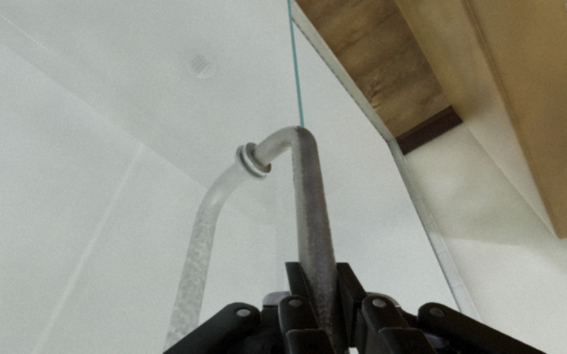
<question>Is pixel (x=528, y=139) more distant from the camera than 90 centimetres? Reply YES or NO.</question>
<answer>NO</answer>
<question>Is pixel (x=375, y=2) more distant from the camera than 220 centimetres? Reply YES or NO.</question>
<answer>NO</answer>
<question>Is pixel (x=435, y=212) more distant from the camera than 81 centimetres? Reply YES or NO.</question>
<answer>YES</answer>
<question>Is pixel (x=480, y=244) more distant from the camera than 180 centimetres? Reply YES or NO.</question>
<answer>NO</answer>
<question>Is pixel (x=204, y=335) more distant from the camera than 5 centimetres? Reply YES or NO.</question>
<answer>YES</answer>
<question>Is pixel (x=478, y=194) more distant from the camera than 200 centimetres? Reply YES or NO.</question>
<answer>NO</answer>
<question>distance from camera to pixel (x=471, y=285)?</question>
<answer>90.1 centimetres</answer>
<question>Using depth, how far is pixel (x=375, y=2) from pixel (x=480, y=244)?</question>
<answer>83.0 centimetres</answer>
